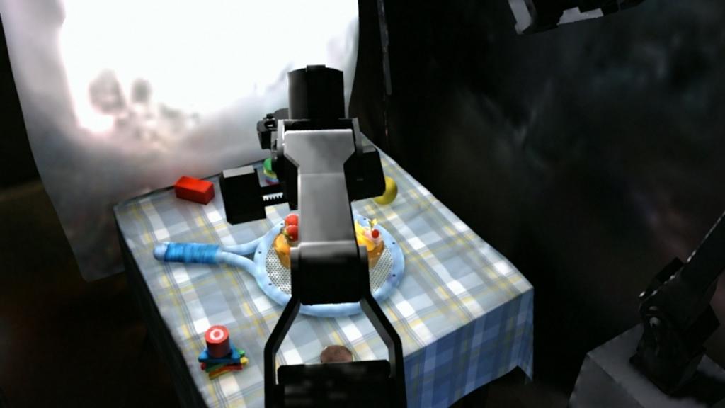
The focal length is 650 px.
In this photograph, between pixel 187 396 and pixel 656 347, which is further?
pixel 187 396

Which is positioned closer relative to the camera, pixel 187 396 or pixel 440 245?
pixel 187 396

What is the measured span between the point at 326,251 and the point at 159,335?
2.241ft

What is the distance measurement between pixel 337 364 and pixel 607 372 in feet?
1.940

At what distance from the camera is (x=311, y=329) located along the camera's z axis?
2.961 feet

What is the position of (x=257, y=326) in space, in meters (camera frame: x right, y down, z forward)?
(-0.146, 0.170, 0.905)

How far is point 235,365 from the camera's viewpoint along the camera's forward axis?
2.732 ft

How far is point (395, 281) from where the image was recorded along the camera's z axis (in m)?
0.962

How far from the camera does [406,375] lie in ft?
2.937

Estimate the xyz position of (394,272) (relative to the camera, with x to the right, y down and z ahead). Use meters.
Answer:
(0.048, 0.102, 0.974)

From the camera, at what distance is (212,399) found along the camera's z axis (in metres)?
0.810

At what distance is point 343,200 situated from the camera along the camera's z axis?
1.558ft

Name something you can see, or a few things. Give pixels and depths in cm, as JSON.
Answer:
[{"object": "blue triangle", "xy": [231, 359], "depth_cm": 82.1}, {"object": "red cylinder", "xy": [215, 339], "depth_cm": 80.7}, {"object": "red rectangular block", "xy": [204, 195], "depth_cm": 110.0}, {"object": "blue racket", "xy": [168, 249], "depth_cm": 99.1}]

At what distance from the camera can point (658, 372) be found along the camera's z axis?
2.748 feet

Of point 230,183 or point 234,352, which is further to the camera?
point 234,352

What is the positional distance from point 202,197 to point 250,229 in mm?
108

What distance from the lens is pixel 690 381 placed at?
0.851 meters

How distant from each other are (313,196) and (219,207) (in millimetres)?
663
